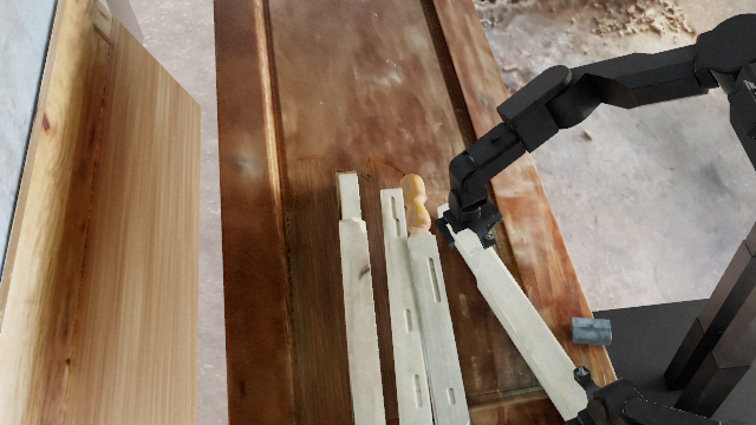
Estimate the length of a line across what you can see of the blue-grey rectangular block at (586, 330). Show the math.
Actual size ≈ 8.6 cm
Opposite edges: (571, 330), (611, 332)
Size in pixels = √((611 - 571)² + (332 - 330)²) = 40 px
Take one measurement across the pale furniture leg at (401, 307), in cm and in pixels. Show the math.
Actual size ≈ 6.4 cm
Opposite edges: (389, 308), (418, 306)
Size in pixels = √((418 - 389)² + (308 - 306)²) = 29 px
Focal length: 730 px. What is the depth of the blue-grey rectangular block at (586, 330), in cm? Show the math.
Depth = focal length × actual size / size in pixels = 730 × 8.6 / 40 = 156.9 cm
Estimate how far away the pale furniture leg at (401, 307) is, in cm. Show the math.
Depth = focal length × actual size / size in pixels = 730 × 6.4 / 29 = 161.1 cm
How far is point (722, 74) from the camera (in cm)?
128.3
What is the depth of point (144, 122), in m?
2.758
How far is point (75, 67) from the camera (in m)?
2.459
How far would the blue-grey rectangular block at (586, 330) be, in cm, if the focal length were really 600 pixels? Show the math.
Depth = focal length × actual size / size in pixels = 600 × 8.6 / 40 = 129.0 cm
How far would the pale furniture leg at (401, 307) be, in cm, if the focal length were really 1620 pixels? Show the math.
Depth = focal length × actual size / size in pixels = 1620 × 6.4 / 29 = 357.5 cm
